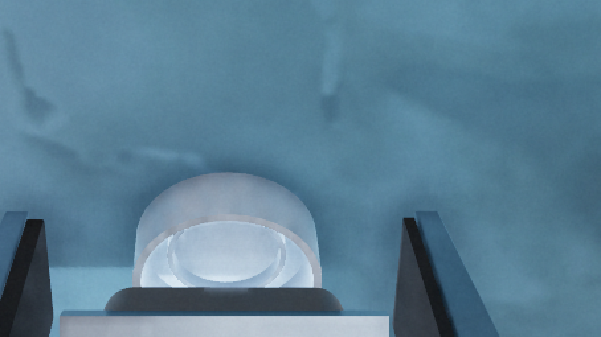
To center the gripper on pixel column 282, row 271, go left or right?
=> Pixel column 282, row 271? right.
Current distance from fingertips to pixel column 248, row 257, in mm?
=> Estimated at 8 millimetres.
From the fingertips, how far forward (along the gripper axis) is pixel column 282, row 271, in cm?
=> Roughly 0.6 centimetres ahead of the tips.
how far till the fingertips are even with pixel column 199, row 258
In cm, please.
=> 0.6 centimetres in the pointing direction.
